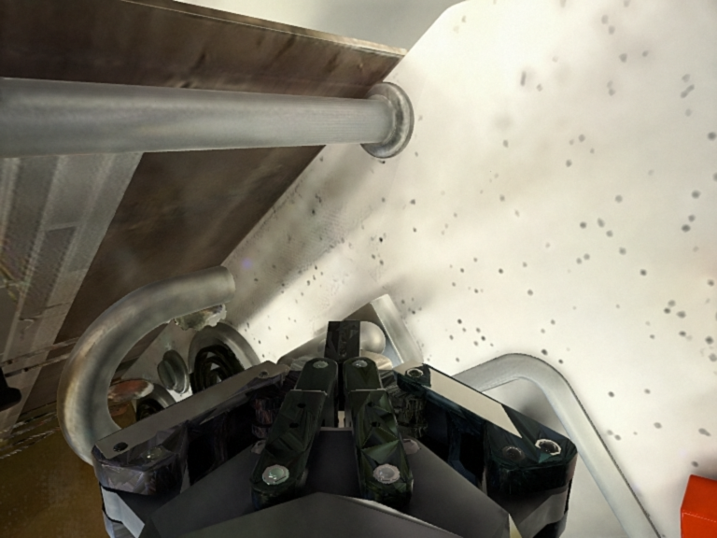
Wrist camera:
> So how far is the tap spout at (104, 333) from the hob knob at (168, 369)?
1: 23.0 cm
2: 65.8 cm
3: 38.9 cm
3
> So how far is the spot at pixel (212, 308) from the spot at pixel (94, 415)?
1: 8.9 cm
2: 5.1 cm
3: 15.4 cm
3
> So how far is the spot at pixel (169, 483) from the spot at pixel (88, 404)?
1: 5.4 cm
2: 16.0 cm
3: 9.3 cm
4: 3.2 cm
3
